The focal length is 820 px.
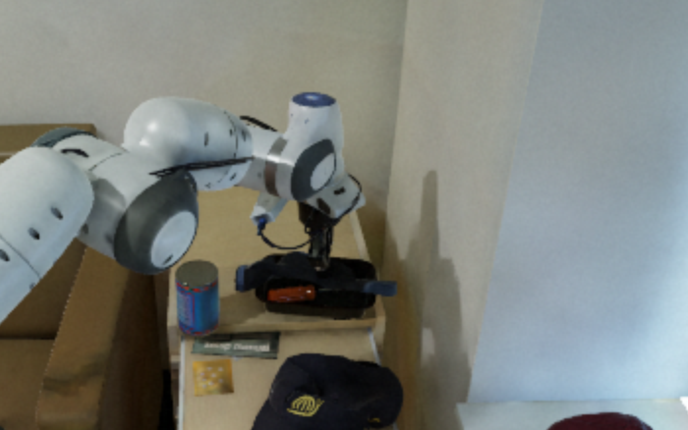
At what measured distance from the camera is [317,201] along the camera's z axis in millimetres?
1314

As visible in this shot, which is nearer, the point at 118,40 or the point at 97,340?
the point at 97,340

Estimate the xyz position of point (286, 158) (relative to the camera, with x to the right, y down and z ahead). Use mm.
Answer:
(-85, -84, 1201)

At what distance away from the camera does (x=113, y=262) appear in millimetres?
1664

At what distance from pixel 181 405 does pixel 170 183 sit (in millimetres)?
604

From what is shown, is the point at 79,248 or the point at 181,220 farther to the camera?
the point at 79,248

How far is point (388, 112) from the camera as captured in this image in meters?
1.88

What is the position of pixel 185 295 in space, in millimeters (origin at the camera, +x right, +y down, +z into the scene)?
(-269, 137, 1390)

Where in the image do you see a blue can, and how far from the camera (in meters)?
[195, 309], 1.402 meters

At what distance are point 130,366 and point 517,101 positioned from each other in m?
0.99

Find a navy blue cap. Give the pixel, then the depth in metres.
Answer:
(327, 389), 1.385 metres

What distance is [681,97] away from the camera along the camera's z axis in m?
1.03

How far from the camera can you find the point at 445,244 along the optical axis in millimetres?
1424

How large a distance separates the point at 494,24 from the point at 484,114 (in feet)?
0.42

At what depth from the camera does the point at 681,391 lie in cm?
131.7

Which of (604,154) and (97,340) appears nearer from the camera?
(604,154)

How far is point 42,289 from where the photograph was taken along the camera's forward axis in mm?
1803

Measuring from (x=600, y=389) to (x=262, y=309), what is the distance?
59.3 cm

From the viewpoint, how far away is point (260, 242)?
168.9cm
